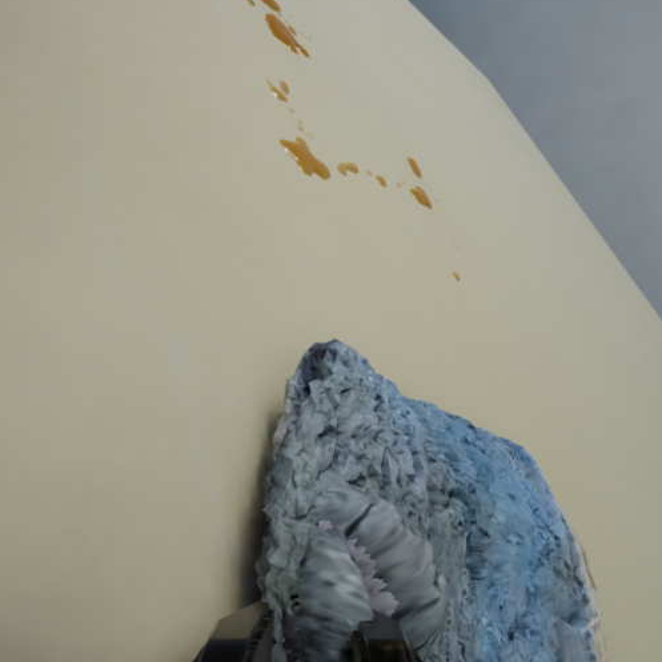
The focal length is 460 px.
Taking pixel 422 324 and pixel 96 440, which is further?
pixel 422 324

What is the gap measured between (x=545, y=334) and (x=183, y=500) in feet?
1.123

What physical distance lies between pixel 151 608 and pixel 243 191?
15.6 centimetres

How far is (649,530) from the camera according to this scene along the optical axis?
298 millimetres

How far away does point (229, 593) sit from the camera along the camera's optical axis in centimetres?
10.1

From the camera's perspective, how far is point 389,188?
1.036 feet

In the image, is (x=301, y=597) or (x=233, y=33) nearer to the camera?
(x=301, y=597)

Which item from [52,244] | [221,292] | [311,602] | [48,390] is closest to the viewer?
[311,602]

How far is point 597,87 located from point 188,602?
1786mm

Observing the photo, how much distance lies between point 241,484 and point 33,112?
0.421ft

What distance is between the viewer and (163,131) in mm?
180

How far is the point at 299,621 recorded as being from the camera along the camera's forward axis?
0.252 feet

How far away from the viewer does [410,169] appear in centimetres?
37.1

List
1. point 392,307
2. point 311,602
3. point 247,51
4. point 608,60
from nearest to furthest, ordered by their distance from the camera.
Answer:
point 311,602 → point 392,307 → point 247,51 → point 608,60

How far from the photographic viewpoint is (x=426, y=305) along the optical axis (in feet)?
0.838

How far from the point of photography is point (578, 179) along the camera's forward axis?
4.852 ft

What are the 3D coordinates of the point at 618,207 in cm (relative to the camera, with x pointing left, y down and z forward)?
(-84.5, -36.2, 140.2)

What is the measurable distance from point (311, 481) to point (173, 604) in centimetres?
3.9

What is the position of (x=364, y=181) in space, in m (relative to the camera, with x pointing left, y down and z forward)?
(-0.020, -0.092, 0.292)

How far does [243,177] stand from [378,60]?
0.387m

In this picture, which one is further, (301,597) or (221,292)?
(221,292)

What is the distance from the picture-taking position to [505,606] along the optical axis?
0.119m

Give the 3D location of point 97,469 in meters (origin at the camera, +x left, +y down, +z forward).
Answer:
(0.051, 0.030, 0.097)
